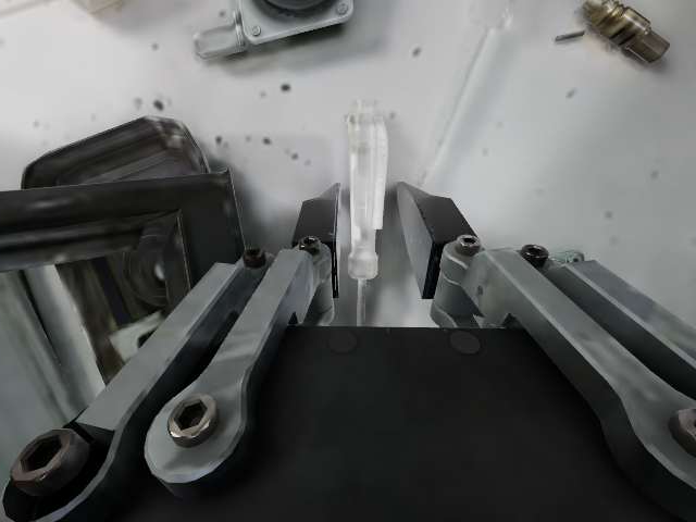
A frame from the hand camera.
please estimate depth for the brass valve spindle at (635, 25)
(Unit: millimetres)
116 mm
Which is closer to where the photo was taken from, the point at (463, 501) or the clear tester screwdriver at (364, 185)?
the point at (463, 501)
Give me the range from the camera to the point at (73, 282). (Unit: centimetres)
12.5 cm
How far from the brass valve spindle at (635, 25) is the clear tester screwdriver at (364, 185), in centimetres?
11.4 cm
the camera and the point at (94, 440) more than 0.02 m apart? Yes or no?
yes
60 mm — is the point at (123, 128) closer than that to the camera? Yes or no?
no
